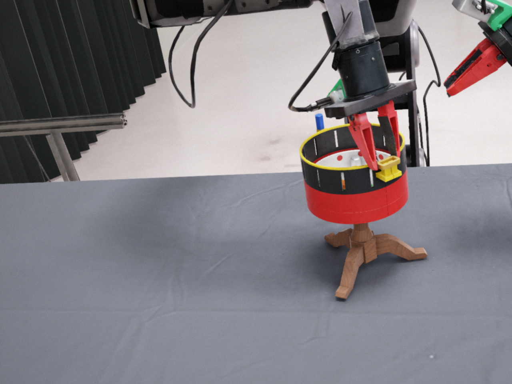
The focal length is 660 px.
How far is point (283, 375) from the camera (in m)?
0.83
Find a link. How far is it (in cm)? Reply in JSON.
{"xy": [397, 161], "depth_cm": 84.0}
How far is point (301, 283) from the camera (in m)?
0.99
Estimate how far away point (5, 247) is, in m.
1.24
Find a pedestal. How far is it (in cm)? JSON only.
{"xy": [360, 242], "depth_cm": 96.8}
